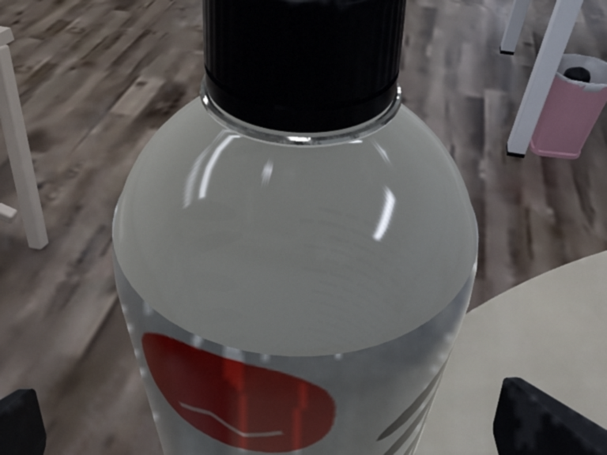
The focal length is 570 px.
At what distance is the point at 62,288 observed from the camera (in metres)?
1.26

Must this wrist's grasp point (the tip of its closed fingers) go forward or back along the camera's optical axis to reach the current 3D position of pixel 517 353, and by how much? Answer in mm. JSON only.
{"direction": "forward", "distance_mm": 195}

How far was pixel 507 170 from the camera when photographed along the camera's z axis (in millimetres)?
1636

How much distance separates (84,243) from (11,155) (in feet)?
0.85

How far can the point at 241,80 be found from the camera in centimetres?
8.0

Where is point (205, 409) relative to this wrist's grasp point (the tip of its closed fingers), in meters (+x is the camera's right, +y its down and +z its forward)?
(-0.011, -0.003, -0.010)

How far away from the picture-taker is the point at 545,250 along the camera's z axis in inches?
55.25

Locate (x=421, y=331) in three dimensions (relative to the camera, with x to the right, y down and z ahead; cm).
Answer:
(1.9, 1.7, 9.3)

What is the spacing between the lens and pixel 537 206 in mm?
1524

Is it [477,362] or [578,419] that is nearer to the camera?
[578,419]

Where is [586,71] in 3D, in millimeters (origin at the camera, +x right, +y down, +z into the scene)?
(778, -429, 1562)

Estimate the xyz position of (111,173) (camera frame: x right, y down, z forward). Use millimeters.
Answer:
(-524, -148, 1555)

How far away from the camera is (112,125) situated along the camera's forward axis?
172.1 cm

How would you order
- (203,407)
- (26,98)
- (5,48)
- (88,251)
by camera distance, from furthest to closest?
1. (26,98)
2. (88,251)
3. (5,48)
4. (203,407)

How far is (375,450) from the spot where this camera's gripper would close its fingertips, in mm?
22

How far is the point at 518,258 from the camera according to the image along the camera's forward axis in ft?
4.53

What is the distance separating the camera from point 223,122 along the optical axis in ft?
0.28

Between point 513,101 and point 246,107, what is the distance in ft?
6.59

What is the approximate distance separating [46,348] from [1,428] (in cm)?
116.9

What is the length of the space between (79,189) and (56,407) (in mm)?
635

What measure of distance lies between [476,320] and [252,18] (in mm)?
280

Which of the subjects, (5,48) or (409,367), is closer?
(409,367)

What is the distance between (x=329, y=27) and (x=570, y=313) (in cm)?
30.5

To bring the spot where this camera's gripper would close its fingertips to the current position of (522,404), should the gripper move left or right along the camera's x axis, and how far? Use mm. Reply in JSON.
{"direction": "right", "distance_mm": 45}

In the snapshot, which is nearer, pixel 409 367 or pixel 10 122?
pixel 409 367

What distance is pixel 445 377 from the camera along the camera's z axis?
0.962ft

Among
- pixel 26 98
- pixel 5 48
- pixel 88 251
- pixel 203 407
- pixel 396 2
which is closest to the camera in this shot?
pixel 396 2
